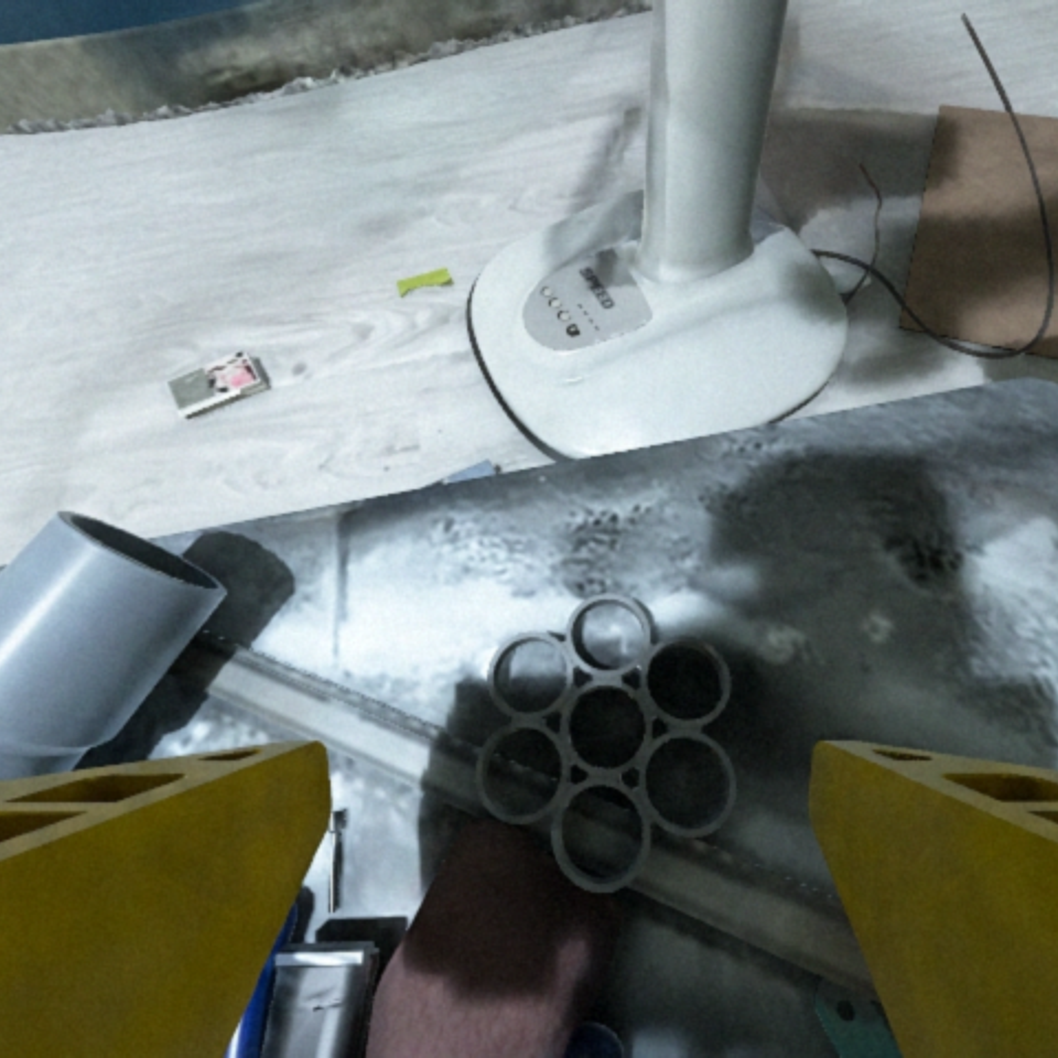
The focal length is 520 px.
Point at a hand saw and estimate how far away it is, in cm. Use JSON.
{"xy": [322, 990], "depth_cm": 10.5}
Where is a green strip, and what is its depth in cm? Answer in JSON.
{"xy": [869, 1043], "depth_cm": 10.3}
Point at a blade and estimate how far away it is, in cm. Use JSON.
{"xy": [267, 695], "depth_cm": 13.9}
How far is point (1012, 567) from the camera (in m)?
0.140
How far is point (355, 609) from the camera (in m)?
0.149
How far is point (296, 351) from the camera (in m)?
0.566
